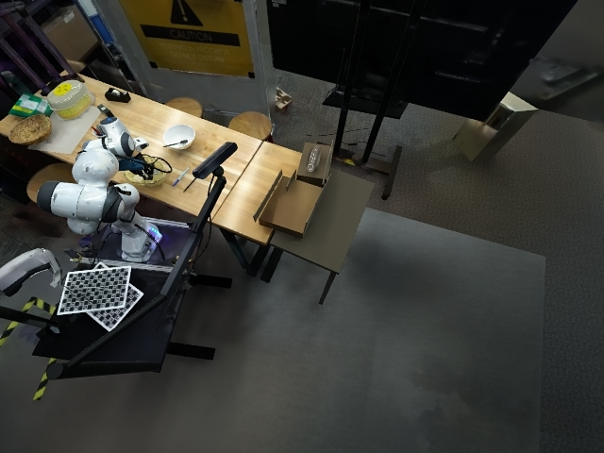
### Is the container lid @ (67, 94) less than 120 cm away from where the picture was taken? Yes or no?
No

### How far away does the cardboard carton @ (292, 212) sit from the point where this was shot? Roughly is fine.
137 cm

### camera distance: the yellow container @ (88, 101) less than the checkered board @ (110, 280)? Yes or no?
No

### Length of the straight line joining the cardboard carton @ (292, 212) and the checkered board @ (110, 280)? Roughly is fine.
92 cm

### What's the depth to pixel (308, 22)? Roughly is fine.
183 cm

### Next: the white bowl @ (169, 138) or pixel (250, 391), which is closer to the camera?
The white bowl @ (169, 138)

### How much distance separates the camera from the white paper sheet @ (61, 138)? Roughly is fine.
163 cm

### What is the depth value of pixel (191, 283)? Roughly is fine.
206 cm

